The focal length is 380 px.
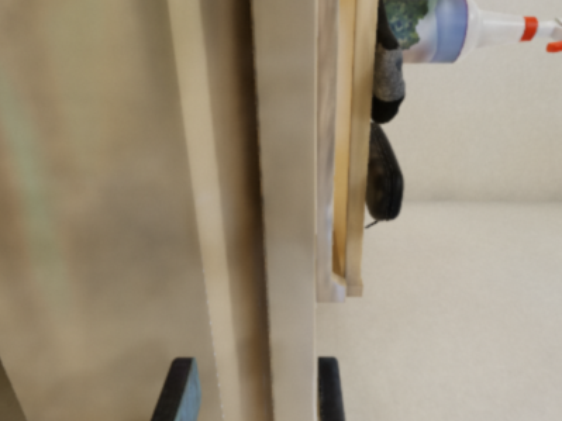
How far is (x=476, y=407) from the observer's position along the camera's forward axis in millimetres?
435

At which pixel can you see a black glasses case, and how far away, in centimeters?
(386, 196), 39.0 centimeters

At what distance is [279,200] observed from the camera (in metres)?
0.133

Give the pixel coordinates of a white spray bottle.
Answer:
(450, 21)

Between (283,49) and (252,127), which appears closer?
(283,49)

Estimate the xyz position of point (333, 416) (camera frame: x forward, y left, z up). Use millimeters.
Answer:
(105, -15, -57)

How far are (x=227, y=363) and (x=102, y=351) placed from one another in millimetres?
53

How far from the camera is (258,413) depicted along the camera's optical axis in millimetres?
190

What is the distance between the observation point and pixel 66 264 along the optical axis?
0.149 m

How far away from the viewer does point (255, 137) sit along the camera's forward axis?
138 mm

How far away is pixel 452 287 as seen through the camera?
65.1 centimetres

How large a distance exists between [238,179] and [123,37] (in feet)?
0.185

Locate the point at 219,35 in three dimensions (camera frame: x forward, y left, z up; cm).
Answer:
(12.2, 1.9, 5.4)

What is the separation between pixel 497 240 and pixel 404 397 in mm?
503

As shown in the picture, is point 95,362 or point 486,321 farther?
point 486,321

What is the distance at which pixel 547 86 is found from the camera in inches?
34.71

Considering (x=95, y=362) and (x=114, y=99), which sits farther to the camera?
(x=95, y=362)

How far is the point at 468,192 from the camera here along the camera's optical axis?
3.268 ft

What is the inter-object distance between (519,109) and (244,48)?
3.264ft
